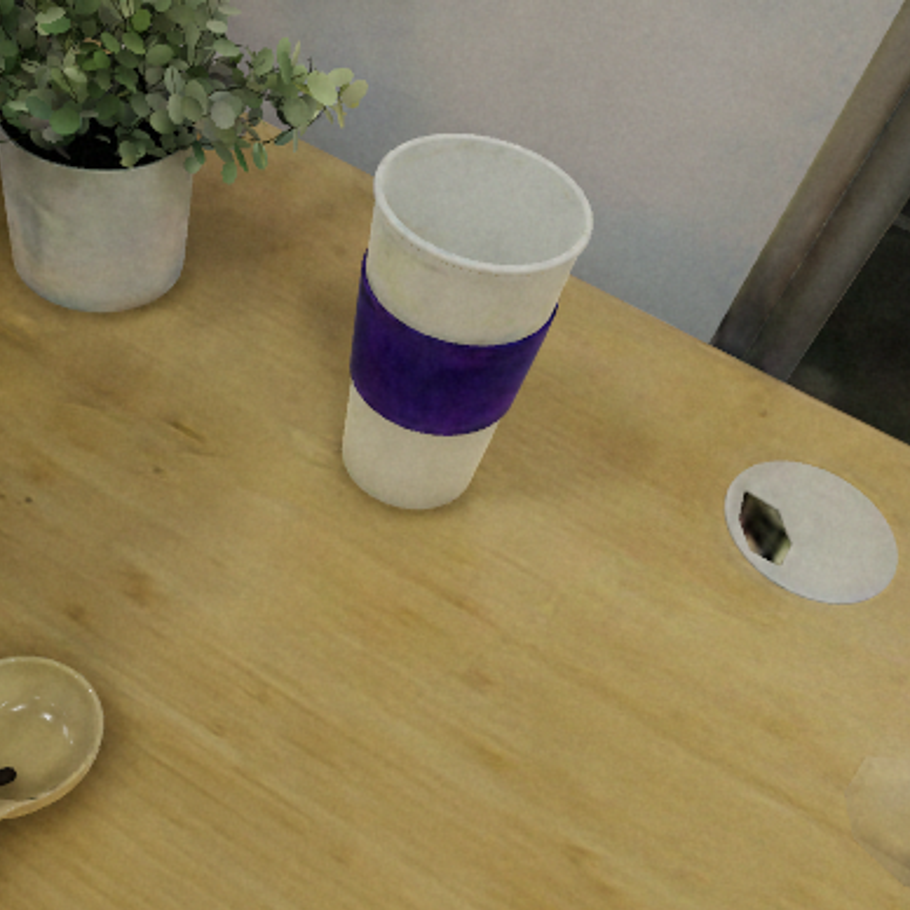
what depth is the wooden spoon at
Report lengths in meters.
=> The distance from the camera to the wooden spoon is 0.454m.
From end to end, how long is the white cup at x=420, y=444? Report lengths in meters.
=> End to end, the white cup at x=420, y=444 spans about 0.170m.
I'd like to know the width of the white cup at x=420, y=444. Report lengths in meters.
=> The physical width of the white cup at x=420, y=444 comes out to 0.081m.
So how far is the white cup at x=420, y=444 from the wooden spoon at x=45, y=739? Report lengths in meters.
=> The vector from the white cup at x=420, y=444 to the wooden spoon at x=45, y=739 has a length of 0.207m.
